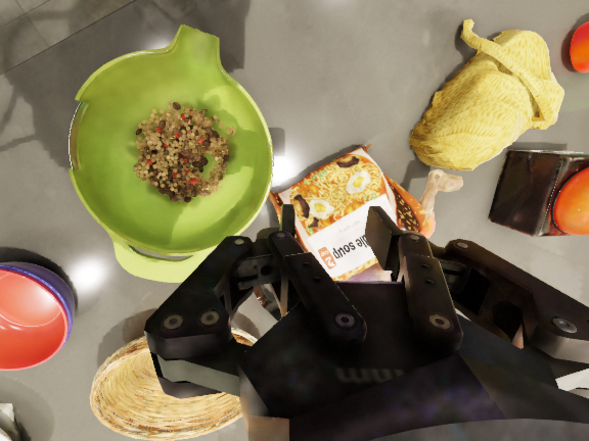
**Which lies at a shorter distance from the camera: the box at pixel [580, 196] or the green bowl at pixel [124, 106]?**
the green bowl

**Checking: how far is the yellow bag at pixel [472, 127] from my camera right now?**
12.8 inches

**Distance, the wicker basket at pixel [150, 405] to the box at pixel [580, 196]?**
24.7 inches

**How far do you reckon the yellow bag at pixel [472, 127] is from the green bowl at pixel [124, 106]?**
14.8 inches

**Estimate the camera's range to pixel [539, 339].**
3.4 inches

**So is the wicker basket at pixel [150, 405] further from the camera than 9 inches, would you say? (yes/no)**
yes

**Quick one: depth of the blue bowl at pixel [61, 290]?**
12.7 inches

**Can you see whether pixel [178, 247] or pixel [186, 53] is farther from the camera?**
pixel [178, 247]

